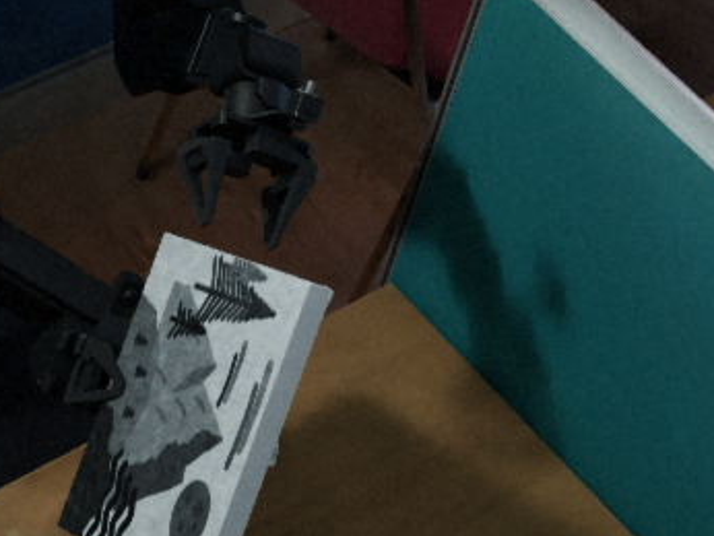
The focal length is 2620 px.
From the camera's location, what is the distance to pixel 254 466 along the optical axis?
224.4 centimetres

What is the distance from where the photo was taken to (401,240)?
2795mm

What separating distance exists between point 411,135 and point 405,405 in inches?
53.01

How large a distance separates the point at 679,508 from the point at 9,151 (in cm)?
153.9

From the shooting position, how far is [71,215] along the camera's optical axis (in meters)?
3.786

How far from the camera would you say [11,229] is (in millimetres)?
2589

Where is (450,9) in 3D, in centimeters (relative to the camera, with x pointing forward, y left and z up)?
(355.7, -12.7, 35.0)

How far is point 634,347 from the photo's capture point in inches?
100.99

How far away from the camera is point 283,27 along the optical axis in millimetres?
4122

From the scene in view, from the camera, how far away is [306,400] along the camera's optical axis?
2.705 meters

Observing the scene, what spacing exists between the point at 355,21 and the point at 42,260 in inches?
35.22

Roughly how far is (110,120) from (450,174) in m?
1.332

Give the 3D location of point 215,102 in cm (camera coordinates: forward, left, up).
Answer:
(398.9, 21.5, 25.2)

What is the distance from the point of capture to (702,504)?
2.583 meters

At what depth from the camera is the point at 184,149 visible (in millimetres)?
2426

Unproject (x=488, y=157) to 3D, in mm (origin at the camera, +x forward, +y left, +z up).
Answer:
(2620, -131, 110)

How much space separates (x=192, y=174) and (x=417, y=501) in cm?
45.0
